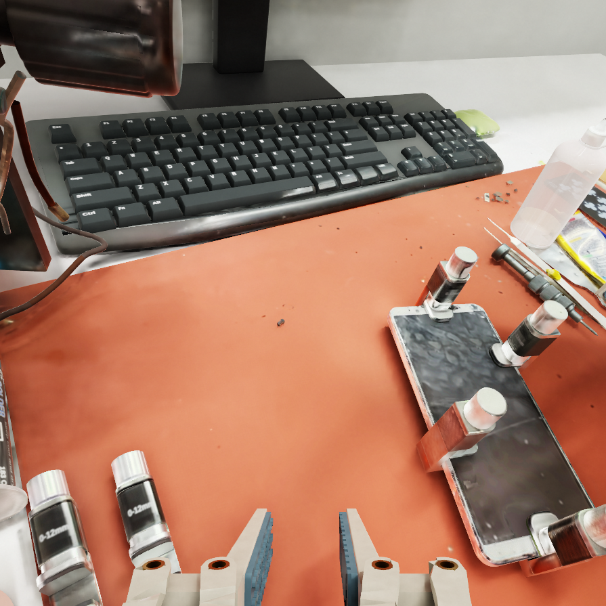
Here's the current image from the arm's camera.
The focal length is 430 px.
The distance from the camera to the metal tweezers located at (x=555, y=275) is 0.351 m.
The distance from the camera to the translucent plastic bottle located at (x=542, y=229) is 0.380 m.
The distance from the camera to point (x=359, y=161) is 0.413 m.
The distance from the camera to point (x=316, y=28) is 0.562 m.
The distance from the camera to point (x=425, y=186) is 0.430 m.
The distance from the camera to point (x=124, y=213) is 0.315 m.
